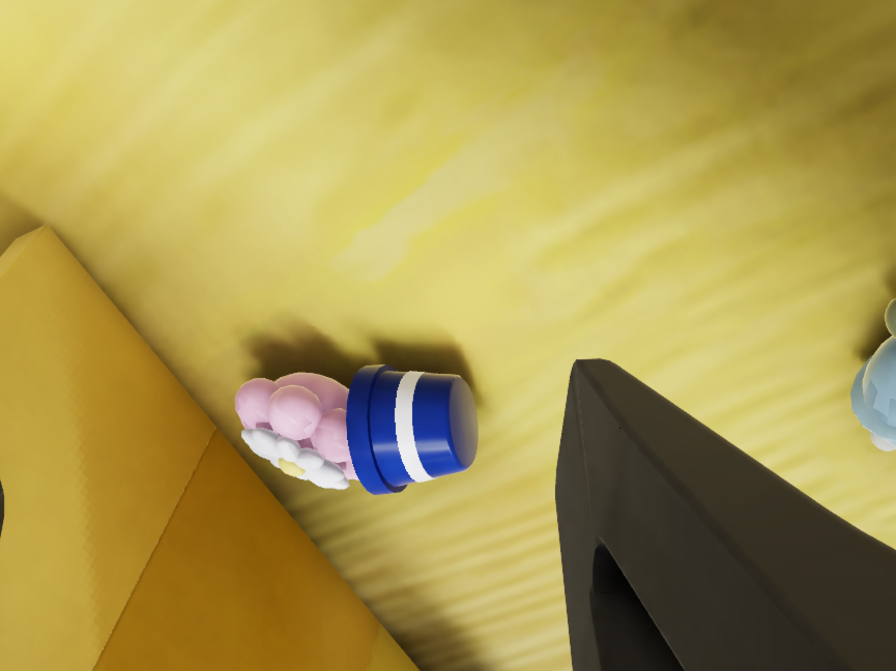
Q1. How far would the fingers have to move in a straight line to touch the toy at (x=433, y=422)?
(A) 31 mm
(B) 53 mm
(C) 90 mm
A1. (C)

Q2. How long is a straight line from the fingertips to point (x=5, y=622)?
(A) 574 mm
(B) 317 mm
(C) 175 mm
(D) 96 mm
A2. (D)

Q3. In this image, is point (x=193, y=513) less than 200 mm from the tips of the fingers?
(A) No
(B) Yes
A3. (B)

